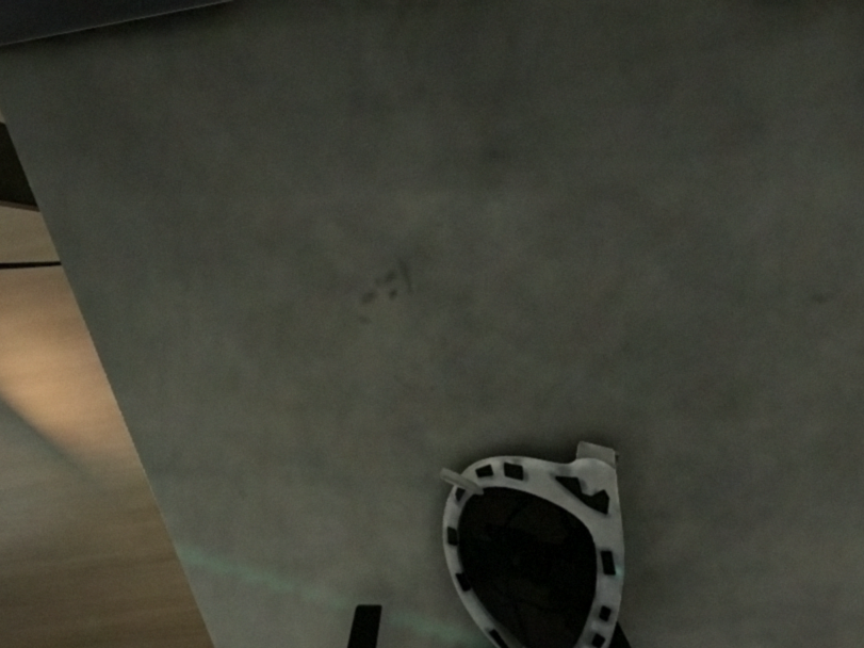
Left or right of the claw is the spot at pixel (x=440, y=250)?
Left.

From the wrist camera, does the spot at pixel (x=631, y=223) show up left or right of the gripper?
Right.

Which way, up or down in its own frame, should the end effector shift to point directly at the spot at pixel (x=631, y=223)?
Up.

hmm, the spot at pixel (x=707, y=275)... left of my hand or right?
Right.

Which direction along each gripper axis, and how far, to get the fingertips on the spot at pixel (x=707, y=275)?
Right: 55 millimeters; up: 99 millimeters; forward: 7 millimeters.

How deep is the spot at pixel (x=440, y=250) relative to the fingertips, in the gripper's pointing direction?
9 millimeters.

